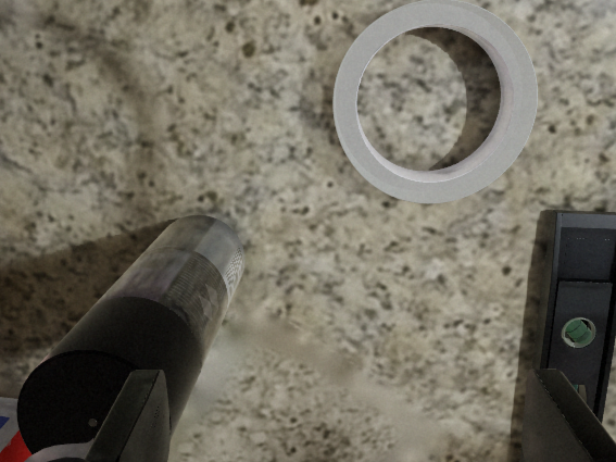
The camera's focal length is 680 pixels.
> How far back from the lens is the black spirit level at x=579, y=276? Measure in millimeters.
372mm
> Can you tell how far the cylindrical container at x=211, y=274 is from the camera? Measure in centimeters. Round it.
31cm
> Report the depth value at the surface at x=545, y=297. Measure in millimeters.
375mm
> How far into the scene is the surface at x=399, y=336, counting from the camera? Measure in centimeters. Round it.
40cm
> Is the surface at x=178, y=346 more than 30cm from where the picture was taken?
no
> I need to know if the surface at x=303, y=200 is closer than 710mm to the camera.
yes
